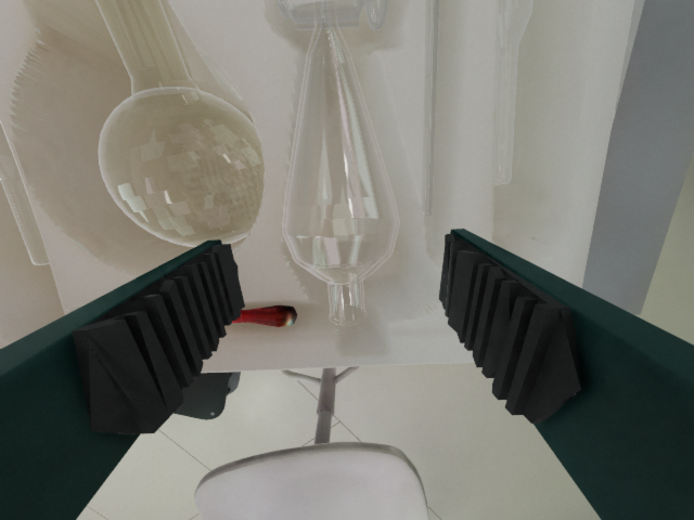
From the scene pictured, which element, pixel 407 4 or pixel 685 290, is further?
pixel 685 290

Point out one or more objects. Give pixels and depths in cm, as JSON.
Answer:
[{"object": "clear glass separating funnel", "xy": [345, 189], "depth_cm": 9.1}, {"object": "long glass tube", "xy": [431, 90], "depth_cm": 9.8}]

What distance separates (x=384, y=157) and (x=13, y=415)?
13.5 cm

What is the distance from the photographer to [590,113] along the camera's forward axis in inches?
3.91

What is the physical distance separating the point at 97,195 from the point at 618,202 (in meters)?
0.464

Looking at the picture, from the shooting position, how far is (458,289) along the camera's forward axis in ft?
0.207

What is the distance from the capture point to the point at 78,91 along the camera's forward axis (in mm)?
118

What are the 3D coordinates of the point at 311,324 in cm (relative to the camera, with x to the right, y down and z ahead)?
(-1.9, 3.5, 13.1)

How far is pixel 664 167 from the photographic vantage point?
261 mm

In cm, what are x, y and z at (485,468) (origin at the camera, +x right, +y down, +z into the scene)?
(77.6, 117.2, 136.3)

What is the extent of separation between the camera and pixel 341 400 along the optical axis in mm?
1253

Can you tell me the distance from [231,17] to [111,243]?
0.122m

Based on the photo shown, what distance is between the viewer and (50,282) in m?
0.146

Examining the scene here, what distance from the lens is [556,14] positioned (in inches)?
3.93

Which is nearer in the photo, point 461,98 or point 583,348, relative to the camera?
point 583,348

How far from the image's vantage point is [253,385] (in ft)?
4.050

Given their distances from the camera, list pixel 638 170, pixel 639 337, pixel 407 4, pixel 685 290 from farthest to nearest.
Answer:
1. pixel 685 290
2. pixel 638 170
3. pixel 407 4
4. pixel 639 337

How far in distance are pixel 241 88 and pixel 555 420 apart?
0.137 meters
